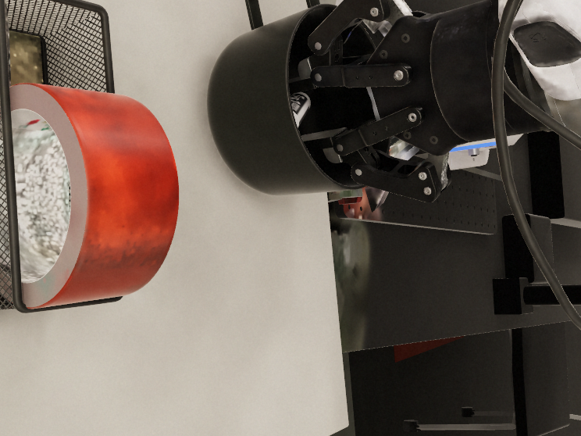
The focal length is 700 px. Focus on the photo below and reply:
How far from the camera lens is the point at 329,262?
592mm

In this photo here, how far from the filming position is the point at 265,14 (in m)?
0.55

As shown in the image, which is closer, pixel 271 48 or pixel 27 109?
pixel 27 109

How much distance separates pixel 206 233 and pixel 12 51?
17.3cm

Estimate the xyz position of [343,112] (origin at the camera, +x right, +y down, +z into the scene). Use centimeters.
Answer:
(4.2, -8.2, 54.3)

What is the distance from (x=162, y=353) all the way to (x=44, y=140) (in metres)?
0.16

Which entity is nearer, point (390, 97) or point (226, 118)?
point (390, 97)

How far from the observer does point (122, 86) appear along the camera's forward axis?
0.43 m

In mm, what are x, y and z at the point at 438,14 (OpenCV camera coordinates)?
(82, -112, 384)

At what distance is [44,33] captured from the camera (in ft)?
1.26

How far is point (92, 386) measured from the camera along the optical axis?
1.311ft

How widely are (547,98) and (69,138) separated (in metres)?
0.22

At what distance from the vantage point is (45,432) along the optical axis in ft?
1.23

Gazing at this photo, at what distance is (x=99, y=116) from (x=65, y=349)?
15.6 cm

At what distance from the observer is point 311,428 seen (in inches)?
21.76

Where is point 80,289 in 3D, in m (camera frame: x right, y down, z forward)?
(-0.089, 0.030, 0.296)

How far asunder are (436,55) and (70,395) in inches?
10.69

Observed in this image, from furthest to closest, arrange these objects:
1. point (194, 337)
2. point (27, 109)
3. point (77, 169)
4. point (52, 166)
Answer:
point (194, 337), point (52, 166), point (27, 109), point (77, 169)

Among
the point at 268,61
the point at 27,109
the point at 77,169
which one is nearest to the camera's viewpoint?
the point at 77,169

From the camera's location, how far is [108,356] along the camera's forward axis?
0.41m

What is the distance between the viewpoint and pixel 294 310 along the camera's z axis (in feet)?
1.80

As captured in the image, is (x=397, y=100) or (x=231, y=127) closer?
(x=397, y=100)

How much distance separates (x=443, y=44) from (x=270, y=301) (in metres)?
0.24
